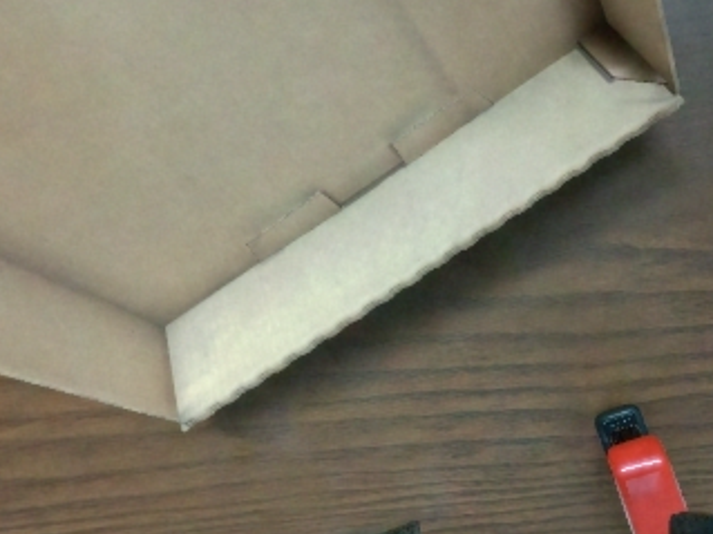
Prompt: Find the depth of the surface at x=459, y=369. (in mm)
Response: 245mm.

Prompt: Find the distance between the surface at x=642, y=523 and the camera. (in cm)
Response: 20.7cm.

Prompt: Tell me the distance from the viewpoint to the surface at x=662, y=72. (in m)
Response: 0.171m.

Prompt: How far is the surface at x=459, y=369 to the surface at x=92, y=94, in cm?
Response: 15.5cm.

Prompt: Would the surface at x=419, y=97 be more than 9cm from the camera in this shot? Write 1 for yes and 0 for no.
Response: 1

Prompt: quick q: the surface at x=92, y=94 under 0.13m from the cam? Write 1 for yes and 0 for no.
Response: 0

